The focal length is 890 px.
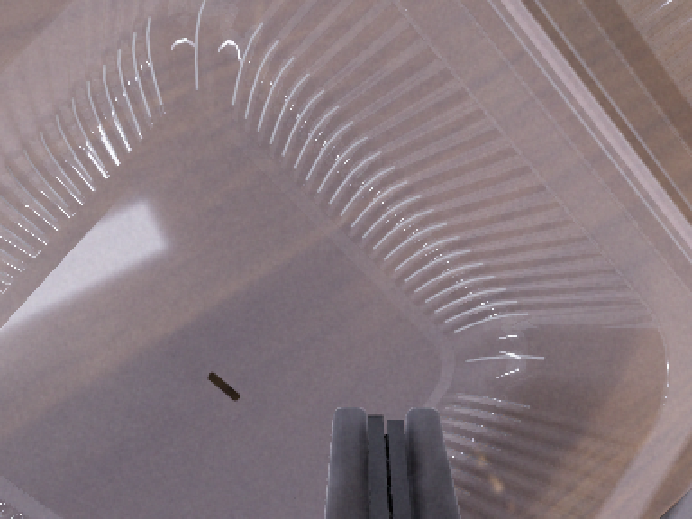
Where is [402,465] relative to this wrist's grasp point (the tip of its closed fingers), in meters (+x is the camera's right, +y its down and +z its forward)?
(0.002, -0.005, -0.014)

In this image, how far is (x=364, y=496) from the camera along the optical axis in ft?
0.329

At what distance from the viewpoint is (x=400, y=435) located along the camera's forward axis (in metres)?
0.109

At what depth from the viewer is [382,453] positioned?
0.106 meters

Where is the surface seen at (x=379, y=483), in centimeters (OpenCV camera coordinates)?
(0.4, 2.6, 10.2)

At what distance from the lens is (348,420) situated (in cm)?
10.9

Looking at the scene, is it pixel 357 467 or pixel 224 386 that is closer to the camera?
pixel 357 467

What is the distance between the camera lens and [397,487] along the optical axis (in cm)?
10.2

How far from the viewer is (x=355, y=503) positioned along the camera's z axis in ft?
0.325

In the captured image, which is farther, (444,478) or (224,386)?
(224,386)

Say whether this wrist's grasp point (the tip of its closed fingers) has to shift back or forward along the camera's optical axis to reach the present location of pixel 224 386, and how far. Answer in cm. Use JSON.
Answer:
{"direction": "forward", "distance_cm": 4.9}

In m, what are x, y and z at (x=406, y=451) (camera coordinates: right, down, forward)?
(0.008, 0.024, 0.111)

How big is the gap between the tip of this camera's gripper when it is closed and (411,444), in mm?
14

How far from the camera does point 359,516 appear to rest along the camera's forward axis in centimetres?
9.8

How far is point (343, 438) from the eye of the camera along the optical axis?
0.350 feet

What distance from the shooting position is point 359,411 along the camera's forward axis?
0.363ft

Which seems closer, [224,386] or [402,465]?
[402,465]

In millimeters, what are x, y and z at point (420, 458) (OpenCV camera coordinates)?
(9, 23, 104)
